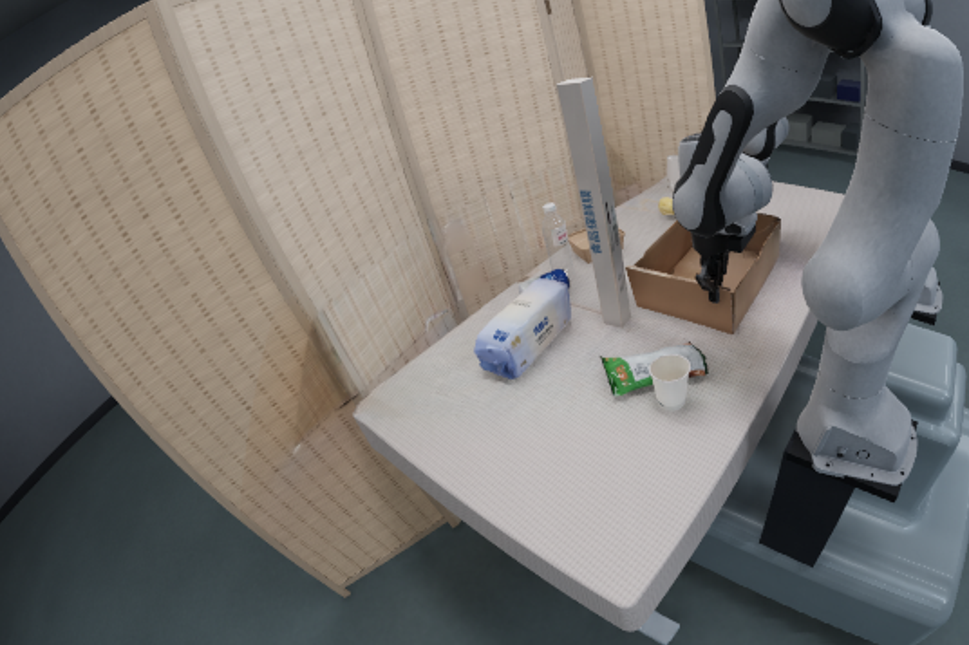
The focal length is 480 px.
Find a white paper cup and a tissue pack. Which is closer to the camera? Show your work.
White paper cup: pixel (669, 385), depth ≈ 80.9 cm
Tissue pack: pixel (494, 345), depth ≈ 97.5 cm
Compare the depths: 80.9 < 97.5
Answer: white paper cup
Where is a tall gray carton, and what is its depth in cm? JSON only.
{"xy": [601, 230], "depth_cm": 93.0}
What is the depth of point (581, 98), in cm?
76.2
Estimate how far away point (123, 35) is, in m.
0.49
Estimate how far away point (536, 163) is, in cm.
146.5
